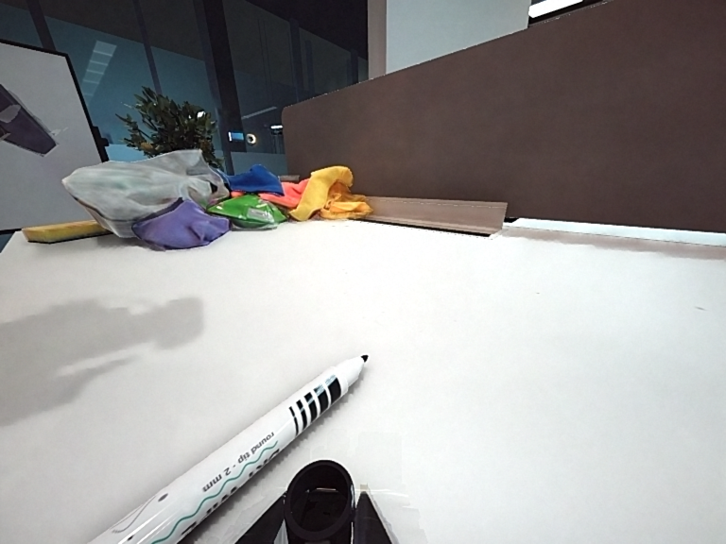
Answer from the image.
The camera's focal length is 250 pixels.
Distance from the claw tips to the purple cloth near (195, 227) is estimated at 44.8 cm.
